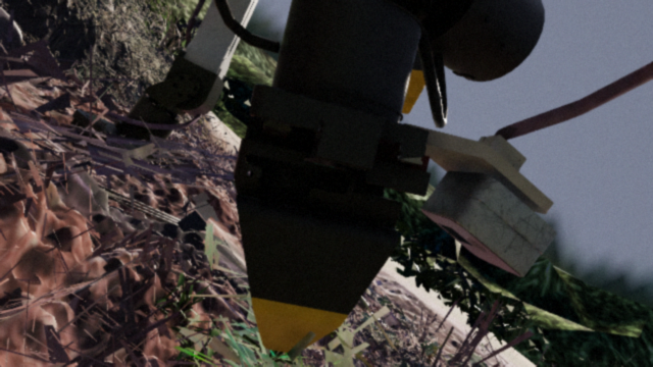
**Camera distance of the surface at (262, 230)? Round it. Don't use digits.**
Six inches

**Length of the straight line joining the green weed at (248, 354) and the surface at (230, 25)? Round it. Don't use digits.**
Six inches

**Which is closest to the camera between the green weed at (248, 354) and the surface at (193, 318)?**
The green weed at (248, 354)

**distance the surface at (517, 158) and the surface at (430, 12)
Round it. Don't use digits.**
Three inches

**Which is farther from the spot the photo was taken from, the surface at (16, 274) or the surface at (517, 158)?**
The surface at (16, 274)

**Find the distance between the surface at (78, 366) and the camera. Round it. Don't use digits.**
Nine inches

